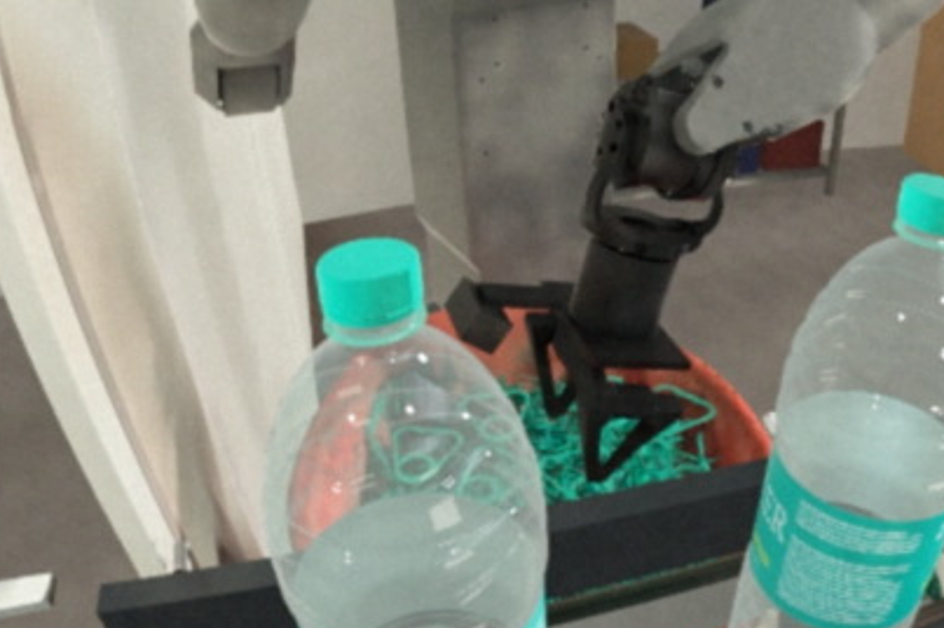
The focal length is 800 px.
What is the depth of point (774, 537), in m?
0.351
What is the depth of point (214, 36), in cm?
59.9
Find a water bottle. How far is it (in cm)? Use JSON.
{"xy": [406, 579], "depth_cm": 21.9}
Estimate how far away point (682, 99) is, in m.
0.426
